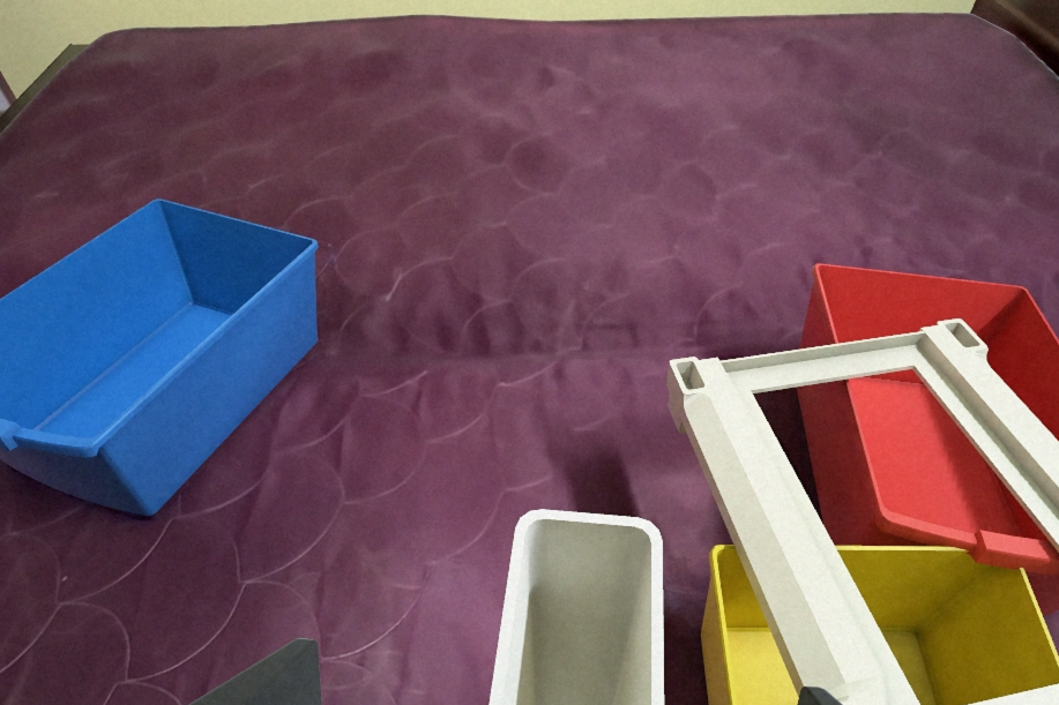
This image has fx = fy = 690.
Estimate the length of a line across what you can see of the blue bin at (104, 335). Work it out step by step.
True size ≈ 35.4 cm
Edge pixels: (13, 468), (245, 221)
Apparent size = √((245 − 13)² + (468 − 221)²) = 339 px
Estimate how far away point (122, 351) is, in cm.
84.4
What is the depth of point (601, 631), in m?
0.13
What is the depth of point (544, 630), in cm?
12.7
